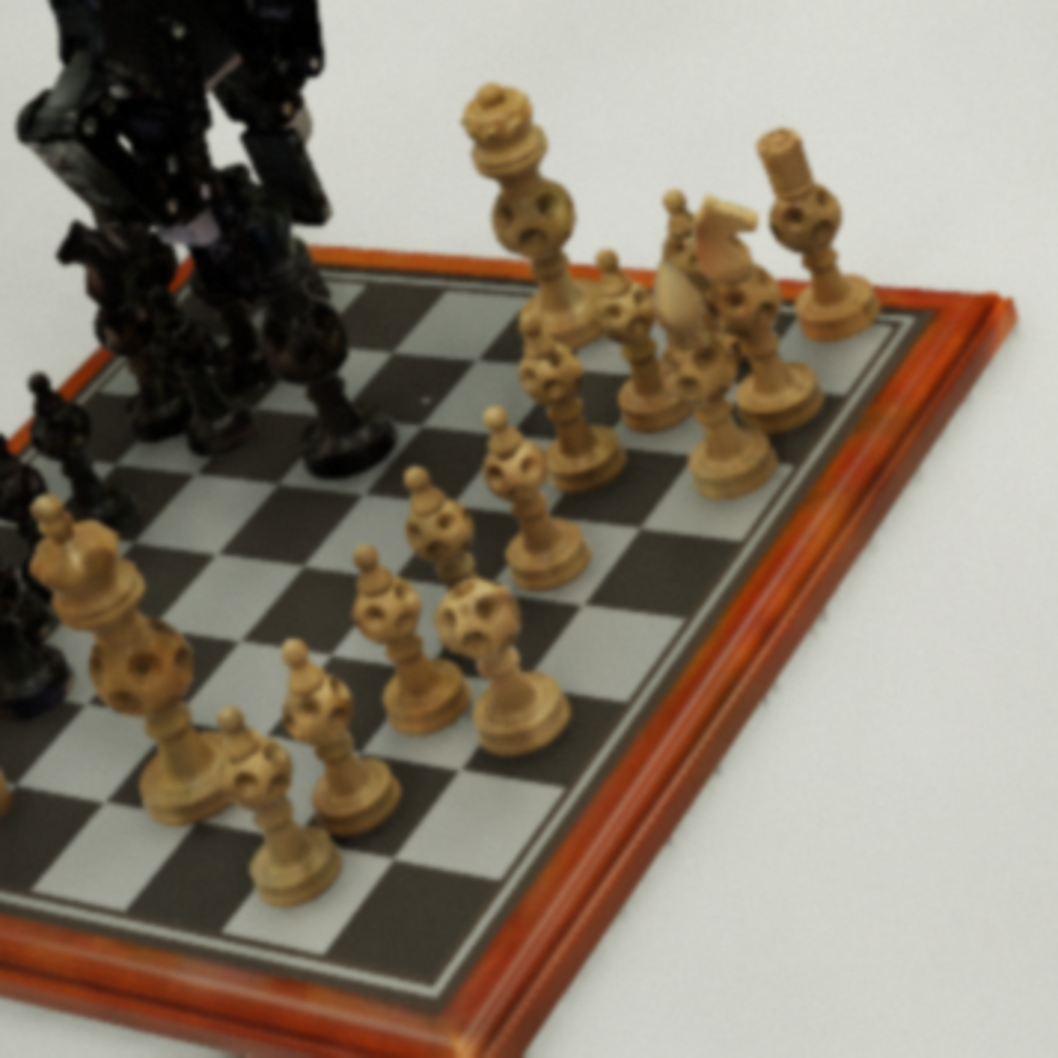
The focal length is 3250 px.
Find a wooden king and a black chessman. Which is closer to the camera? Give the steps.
Wooden king: pixel (120, 664), depth ≈ 99.1 cm
Black chessman: pixel (120, 298), depth ≈ 118.2 cm
Compare the depths: 99.1 < 118.2
Answer: wooden king
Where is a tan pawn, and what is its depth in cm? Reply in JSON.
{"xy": [248, 777], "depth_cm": 95.8}
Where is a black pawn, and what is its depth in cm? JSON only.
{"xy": [69, 426], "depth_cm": 114.3}
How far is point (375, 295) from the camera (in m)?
1.253
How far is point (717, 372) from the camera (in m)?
1.057
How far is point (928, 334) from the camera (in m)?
1.126
